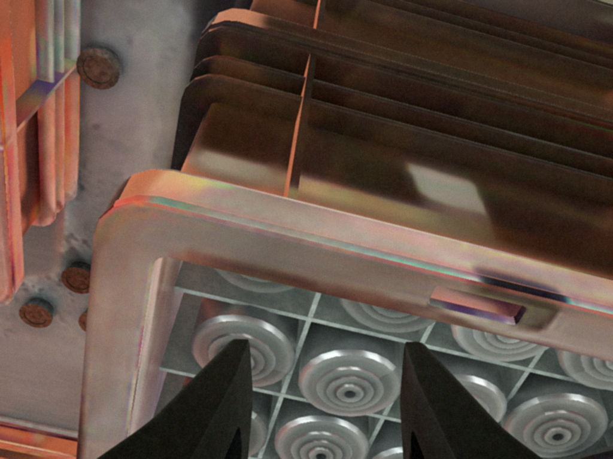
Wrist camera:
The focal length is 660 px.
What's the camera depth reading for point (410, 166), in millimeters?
209
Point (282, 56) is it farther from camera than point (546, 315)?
yes
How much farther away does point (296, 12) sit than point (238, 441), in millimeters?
189
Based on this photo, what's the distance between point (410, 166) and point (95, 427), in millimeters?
122
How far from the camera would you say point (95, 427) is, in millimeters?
189
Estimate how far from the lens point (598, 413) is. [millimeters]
233
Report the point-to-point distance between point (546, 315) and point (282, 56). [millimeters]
134
